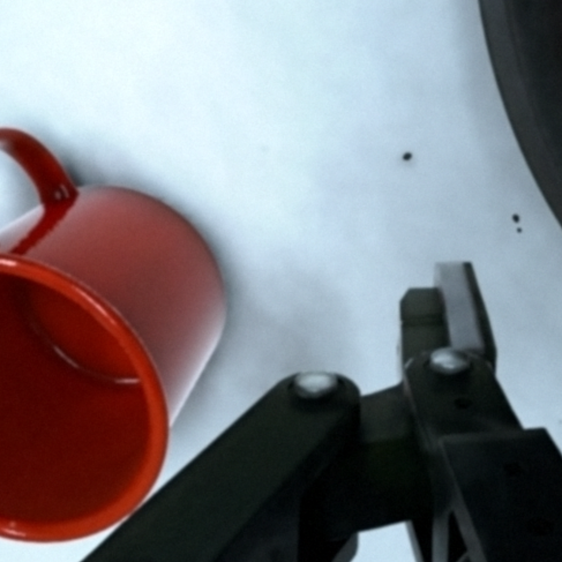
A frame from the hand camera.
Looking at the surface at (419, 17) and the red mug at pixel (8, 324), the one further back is the red mug at pixel (8, 324).
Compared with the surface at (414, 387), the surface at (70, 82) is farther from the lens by 7.4 inches.
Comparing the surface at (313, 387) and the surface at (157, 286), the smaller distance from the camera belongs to the surface at (313, 387).
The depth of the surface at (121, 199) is 12.0 inches.
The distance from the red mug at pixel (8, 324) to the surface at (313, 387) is 9.4 inches.
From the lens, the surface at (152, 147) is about 12.2 inches away.
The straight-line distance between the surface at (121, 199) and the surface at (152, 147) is 0.8 inches.
